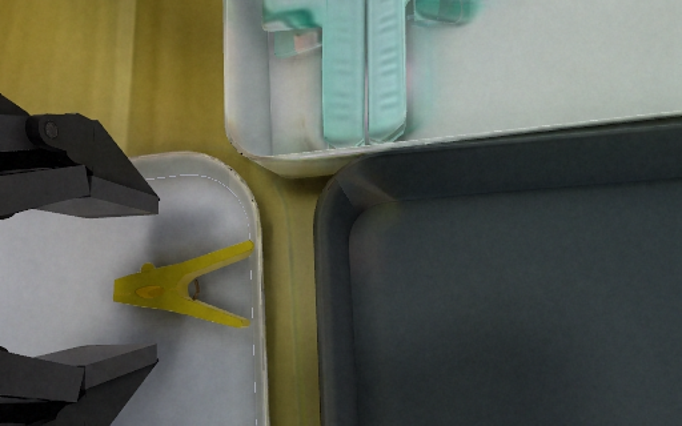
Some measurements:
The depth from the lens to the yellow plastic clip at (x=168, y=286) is 17.8 cm.
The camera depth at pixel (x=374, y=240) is 18.3 cm.
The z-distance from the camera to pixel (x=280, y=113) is 20.1 cm.
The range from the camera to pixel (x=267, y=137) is 19.3 cm.
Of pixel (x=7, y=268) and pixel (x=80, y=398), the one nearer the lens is pixel (x=80, y=398).
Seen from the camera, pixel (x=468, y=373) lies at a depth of 16.8 cm.
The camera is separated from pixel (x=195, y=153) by 18.8 cm.
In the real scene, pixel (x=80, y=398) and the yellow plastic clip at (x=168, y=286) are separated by 6.5 cm, point to point.
